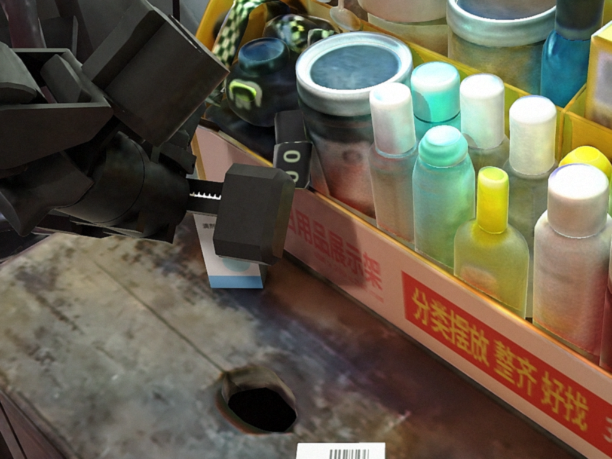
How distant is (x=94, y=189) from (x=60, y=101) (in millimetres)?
53

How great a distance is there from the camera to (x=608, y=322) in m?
0.632

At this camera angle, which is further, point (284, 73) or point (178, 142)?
point (284, 73)

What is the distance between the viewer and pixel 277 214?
0.661m

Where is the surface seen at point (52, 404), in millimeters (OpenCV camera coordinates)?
(-188, 130, 770)

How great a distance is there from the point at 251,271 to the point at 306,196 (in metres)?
0.082

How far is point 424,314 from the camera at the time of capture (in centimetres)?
74.5

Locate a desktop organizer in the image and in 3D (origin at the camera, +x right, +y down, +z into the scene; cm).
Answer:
(498,340), at (12.7, 7.4, 68.8)

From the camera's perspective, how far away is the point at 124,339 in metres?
0.813

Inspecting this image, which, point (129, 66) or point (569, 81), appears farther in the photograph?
point (569, 81)

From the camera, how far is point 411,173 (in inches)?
28.52

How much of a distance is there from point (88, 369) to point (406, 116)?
312 mm

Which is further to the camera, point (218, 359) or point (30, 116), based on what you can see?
point (218, 359)

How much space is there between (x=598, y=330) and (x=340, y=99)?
0.771 ft

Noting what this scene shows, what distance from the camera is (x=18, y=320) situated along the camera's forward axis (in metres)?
0.844

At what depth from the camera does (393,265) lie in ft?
2.437

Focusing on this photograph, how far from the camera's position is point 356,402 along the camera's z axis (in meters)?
0.738

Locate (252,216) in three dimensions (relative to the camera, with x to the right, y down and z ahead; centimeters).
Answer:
(-3.4, -0.9, 66.0)
